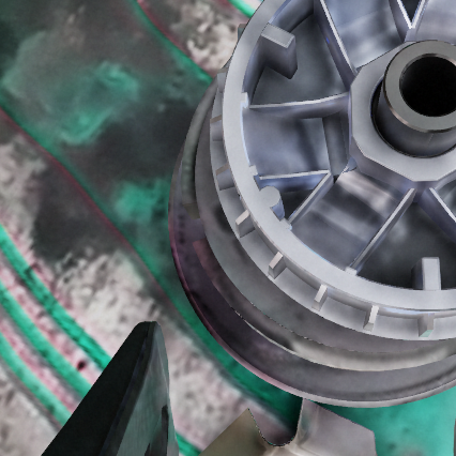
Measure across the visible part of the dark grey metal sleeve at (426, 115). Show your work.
Actual size ≈ 2.9 cm
Opposite edges: (418, 156), (442, 40)
Size in pixels = √((442 − 418)² + (156 − 40)²) = 118 px
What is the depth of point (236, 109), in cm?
18.5
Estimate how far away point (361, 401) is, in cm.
25.0
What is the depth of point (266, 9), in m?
0.192
